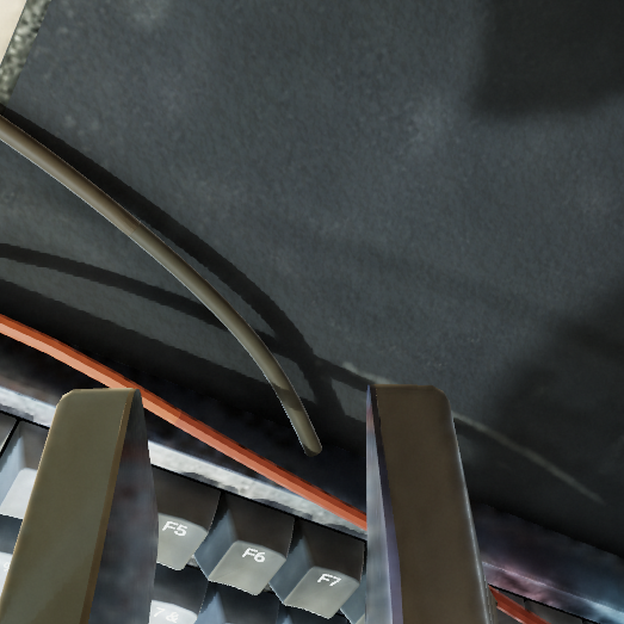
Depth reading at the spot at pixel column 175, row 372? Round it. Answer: It's roughly 23 cm from the lens.
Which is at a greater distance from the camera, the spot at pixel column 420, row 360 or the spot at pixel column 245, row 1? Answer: The more distant is the spot at pixel column 420, row 360.
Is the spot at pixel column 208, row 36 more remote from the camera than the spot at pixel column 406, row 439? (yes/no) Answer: yes
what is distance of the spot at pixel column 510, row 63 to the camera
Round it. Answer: Around 20 cm.
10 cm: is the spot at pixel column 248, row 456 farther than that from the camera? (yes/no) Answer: yes
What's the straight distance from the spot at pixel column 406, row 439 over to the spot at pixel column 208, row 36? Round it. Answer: It comes to 14 cm.
